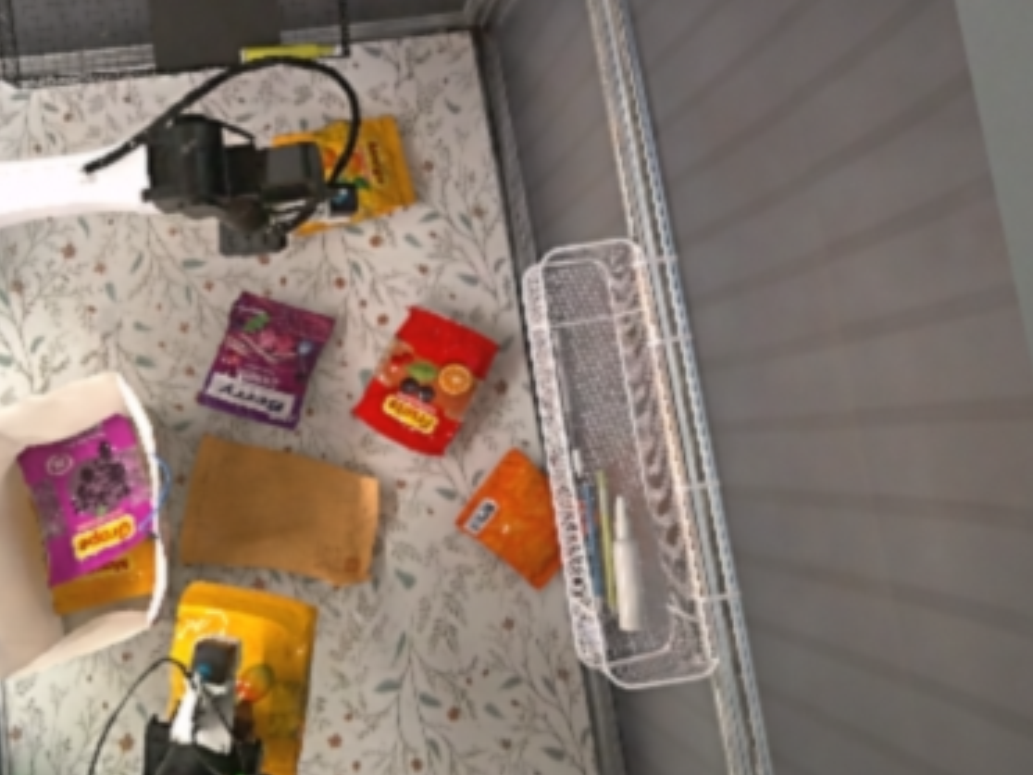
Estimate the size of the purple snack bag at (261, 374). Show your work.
Real size ~ 15.0 cm
Opposite edges: (246, 416), (286, 305)
Size in the image = sqrt((286 - 246)**2 + (416 - 305)**2) = 118 px
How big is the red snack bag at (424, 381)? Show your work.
Real size ~ 17.1 cm
Opposite edges: (395, 441), (455, 322)
Size in the image = sqrt((455 - 395)**2 + (441 - 322)**2) = 133 px
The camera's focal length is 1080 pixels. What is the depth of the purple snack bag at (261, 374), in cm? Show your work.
Distance = focal length * real size / size in the image = 1080 * 15.0 / 118 = 137.3 cm
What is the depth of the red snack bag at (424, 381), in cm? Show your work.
Distance = focal length * real size / size in the image = 1080 * 17.1 / 133 = 138.9 cm
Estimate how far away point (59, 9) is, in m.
1.360
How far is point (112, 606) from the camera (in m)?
1.317
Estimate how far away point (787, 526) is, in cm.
85.5
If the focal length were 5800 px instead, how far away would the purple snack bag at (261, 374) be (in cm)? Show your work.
Distance = focal length * real size / size in the image = 5800 * 15.0 / 118 = 737.3 cm
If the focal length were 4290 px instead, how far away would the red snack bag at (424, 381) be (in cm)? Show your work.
Distance = focal length * real size / size in the image = 4290 * 17.1 / 133 = 551.6 cm
